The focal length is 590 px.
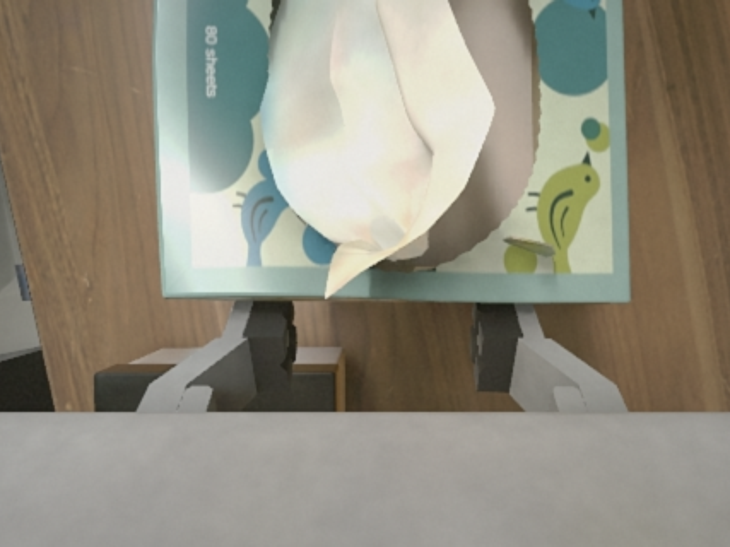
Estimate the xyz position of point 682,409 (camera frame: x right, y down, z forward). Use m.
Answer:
(0.193, 0.083, 0.355)

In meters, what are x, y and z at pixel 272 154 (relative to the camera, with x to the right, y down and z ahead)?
(-0.021, -0.027, 0.135)

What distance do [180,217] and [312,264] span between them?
0.105 feet

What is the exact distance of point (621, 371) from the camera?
0.355m

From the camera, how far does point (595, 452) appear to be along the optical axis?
9.8 cm

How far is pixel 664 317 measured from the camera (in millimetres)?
353

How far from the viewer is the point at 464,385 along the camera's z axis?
1.176 feet

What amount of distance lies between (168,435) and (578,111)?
112 millimetres

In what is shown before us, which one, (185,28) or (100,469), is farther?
(185,28)

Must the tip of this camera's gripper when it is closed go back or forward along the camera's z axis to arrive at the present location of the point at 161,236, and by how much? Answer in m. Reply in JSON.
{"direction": "back", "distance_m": 0.021}

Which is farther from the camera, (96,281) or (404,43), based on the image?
(96,281)

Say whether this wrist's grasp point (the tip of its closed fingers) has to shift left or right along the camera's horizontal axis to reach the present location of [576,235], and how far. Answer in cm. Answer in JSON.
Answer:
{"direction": "right", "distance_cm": 4.4}

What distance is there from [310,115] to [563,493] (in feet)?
0.291

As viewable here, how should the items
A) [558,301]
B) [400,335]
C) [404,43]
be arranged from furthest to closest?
[400,335] > [558,301] > [404,43]

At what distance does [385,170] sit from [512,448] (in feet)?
0.174

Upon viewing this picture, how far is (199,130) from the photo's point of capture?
14.0cm

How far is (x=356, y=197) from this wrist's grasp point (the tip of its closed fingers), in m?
0.051

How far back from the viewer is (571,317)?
35.5cm

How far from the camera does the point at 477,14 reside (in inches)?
6.86

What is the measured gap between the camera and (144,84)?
35.8 cm

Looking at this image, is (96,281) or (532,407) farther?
(96,281)

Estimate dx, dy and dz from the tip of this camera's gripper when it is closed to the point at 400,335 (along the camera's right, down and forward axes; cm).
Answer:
(1.7, 2.6, 19.9)

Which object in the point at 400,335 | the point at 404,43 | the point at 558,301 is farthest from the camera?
the point at 400,335

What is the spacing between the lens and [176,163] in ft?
0.457

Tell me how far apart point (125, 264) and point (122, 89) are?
104 mm

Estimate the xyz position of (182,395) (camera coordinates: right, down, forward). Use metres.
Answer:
(-0.037, 0.025, 0.123)

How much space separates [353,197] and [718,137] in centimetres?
32.1
